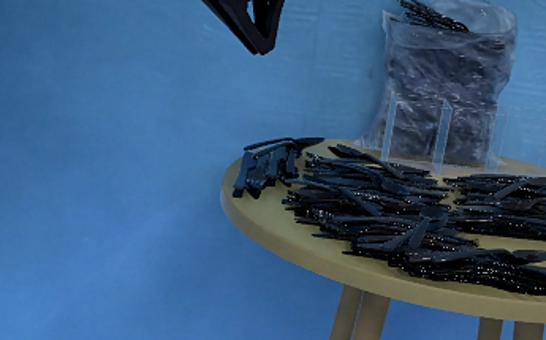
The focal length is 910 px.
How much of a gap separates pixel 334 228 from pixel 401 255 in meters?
0.082

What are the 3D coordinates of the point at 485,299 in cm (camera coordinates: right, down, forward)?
(20.7, 12.7, 89.8)

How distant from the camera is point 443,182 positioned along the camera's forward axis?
1264 millimetres

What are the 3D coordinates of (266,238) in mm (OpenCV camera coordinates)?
(-7, 75, 1006)

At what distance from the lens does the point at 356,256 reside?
3.143ft

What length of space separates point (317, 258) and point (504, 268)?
18.7 cm

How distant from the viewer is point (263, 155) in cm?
121.4

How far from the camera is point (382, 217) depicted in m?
1.014

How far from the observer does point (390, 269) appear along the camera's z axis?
0.935 meters

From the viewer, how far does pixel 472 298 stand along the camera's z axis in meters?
0.899

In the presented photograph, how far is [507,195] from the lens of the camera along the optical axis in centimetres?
118.7

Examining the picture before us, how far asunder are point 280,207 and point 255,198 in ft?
0.117

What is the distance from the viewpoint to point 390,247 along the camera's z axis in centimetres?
93.1

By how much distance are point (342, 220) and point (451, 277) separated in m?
0.147

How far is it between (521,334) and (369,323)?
0.598ft

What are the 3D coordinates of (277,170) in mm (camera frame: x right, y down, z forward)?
(6, 1, 1176)

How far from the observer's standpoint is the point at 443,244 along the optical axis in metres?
0.995

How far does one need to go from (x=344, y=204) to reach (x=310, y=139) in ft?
0.760
